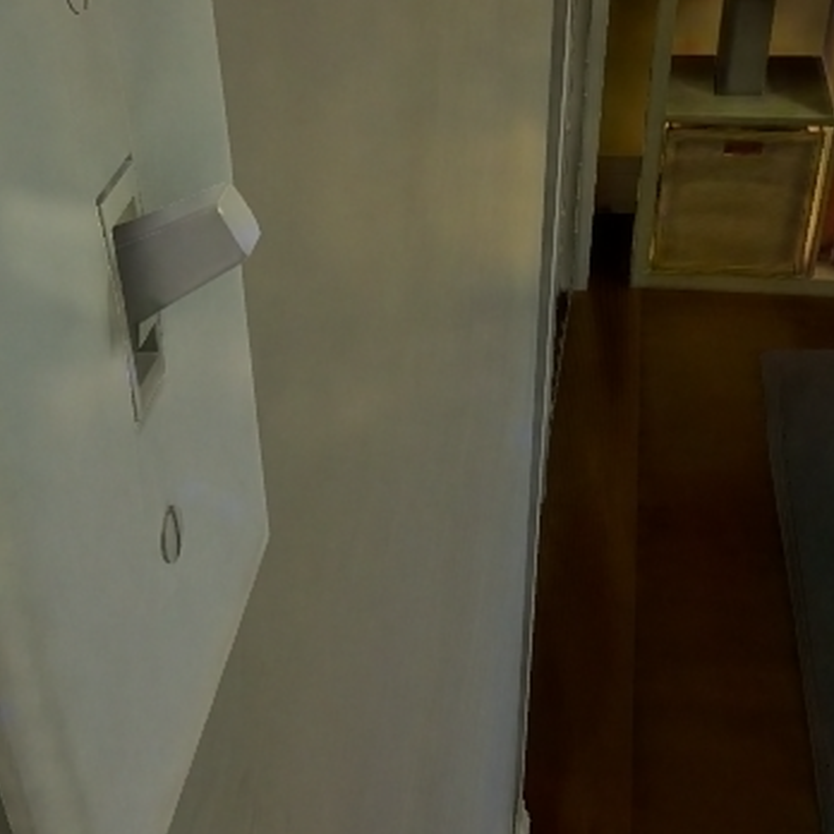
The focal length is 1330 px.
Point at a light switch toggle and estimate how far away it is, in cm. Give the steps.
Position in the image: (188, 260)
Edge pixels: (122, 290), (239, 194)
Size in the image = √((239 − 122)² + (290 − 194)²) = 151 px
Physical size ≈ 1.5 cm
Depth = focal length × physical size ÷ size in the image = 1330 × 1.5 ÷ 151 = 13.2 cm
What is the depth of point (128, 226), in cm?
12.9
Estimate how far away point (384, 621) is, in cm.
36.7
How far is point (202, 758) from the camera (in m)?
0.190
